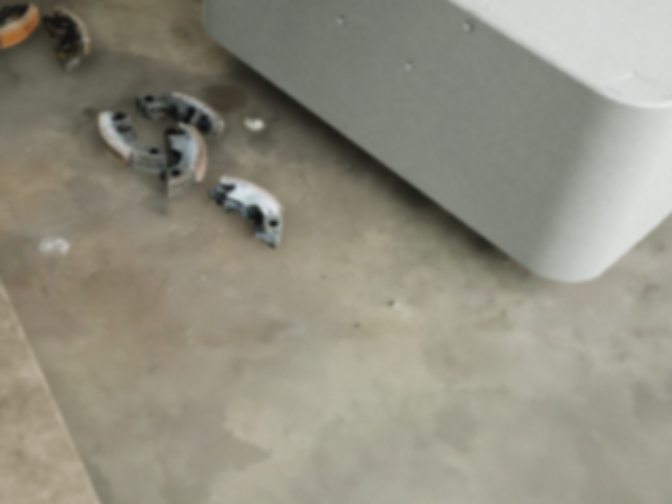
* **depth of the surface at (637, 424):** 78.8 cm.
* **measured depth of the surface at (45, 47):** 103.7 cm.
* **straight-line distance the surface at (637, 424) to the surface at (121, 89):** 60.1 cm.
